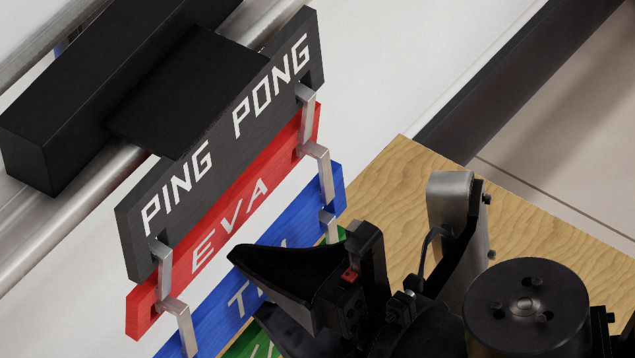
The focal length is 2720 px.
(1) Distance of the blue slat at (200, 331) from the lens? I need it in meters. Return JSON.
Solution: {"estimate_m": 1.42}
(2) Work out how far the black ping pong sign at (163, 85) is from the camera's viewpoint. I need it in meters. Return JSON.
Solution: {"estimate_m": 1.36}
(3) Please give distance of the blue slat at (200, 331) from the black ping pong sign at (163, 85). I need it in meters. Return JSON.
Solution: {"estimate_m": 0.14}
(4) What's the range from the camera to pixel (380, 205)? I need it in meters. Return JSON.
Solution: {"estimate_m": 1.77}
